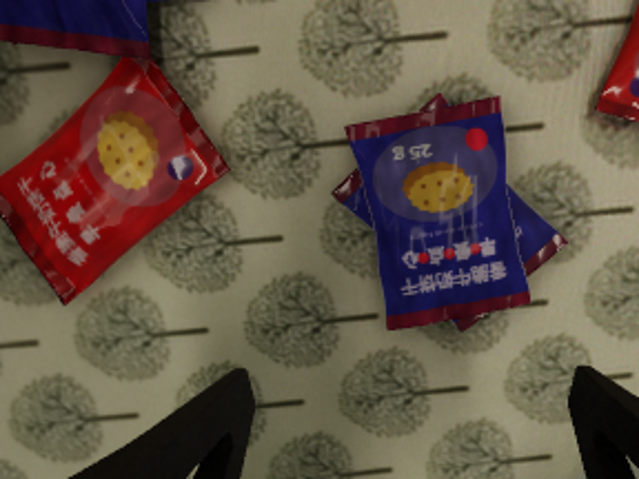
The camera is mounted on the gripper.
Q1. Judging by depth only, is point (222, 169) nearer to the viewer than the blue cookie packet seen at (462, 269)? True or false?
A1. false

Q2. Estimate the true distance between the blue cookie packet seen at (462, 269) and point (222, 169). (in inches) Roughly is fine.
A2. approx. 5 in

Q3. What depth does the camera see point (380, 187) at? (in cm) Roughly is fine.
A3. approx. 19 cm

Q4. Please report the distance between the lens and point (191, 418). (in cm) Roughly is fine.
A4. approx. 9 cm

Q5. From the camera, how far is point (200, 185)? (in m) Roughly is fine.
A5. approx. 0.22 m

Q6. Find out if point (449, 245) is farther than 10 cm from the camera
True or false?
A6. true

